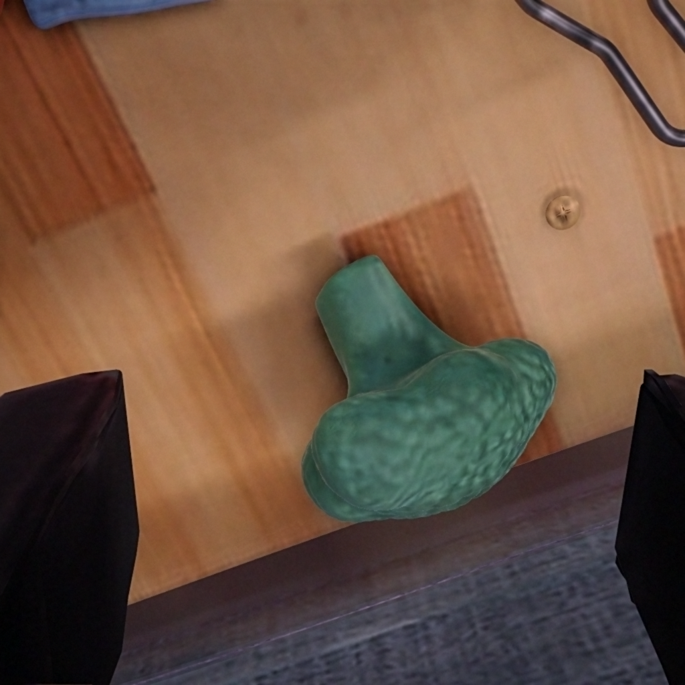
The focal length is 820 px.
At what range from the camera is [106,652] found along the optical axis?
7.5 centimetres

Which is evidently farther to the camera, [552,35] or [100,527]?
[552,35]

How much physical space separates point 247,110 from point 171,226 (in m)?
0.03

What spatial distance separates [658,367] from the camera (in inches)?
7.26

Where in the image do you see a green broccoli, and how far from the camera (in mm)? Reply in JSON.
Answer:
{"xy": [444, 429], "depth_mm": 139}

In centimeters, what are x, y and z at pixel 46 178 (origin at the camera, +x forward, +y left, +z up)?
(16.7, 6.0, 3.3)

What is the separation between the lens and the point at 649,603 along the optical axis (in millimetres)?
83

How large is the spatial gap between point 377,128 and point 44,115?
0.216 feet

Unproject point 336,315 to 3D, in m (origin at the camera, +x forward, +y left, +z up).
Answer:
(0.160, 0.001, 0.005)

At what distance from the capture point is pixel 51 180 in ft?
0.55

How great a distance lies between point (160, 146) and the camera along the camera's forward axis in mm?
165

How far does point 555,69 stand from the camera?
16.0cm

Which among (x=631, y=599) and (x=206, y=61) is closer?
(x=631, y=599)

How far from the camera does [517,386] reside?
14.5 cm

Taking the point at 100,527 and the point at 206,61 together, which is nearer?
the point at 100,527

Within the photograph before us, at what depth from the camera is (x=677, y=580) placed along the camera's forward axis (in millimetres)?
76

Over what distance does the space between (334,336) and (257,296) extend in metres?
0.02
